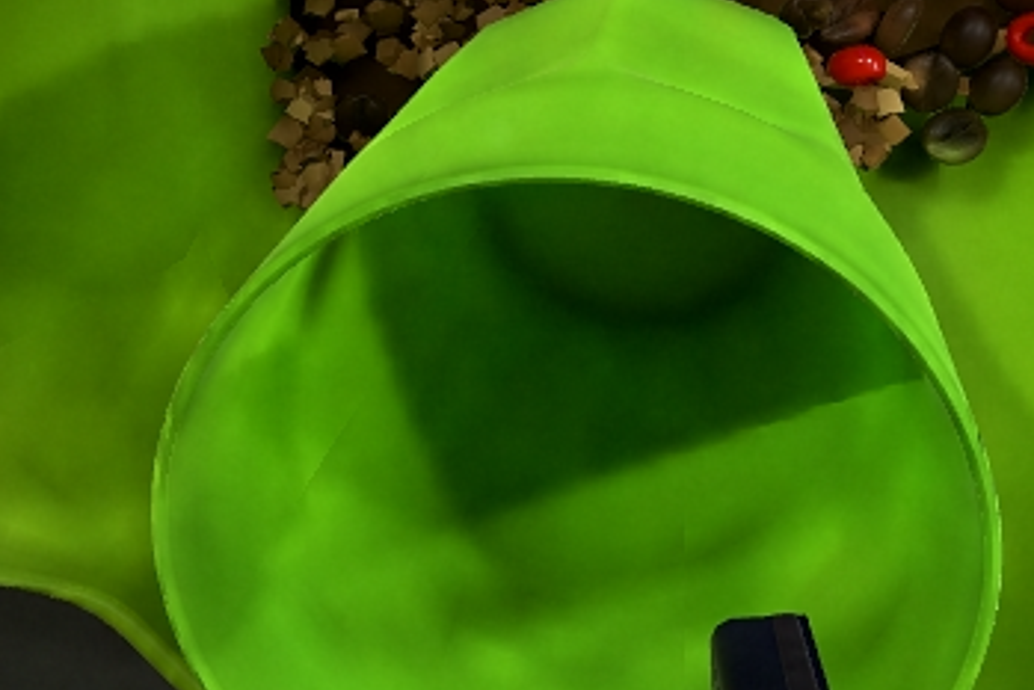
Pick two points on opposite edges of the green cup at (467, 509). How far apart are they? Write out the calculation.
Real size ≈ 8.6 cm
Edges: (174, 635), (932, 311)
Size in pixels = √((932 − 174)² + (635 − 311)²) = 824 px
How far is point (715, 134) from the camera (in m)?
0.225
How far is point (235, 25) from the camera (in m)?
0.319
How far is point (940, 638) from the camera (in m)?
0.233
